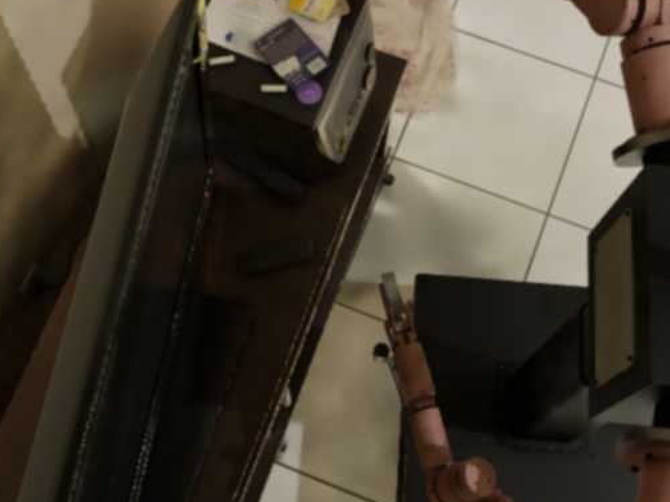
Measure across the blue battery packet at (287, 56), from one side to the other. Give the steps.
Actual span ≈ 8.5 cm
Opposite edges: (274, 69), (309, 38)
Span in pixels = √((309 − 274)² + (69 − 38)²) = 47 px
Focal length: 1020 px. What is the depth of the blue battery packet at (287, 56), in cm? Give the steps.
Depth = focal length × actual span / span in pixels = 1020 × 8.5 / 47 = 184.5 cm
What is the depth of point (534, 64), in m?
2.820
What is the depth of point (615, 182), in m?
2.712
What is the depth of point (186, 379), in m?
1.833
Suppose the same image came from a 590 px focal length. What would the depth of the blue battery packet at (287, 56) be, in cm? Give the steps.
Depth = focal length × actual span / span in pixels = 590 × 8.5 / 47 = 106.7 cm
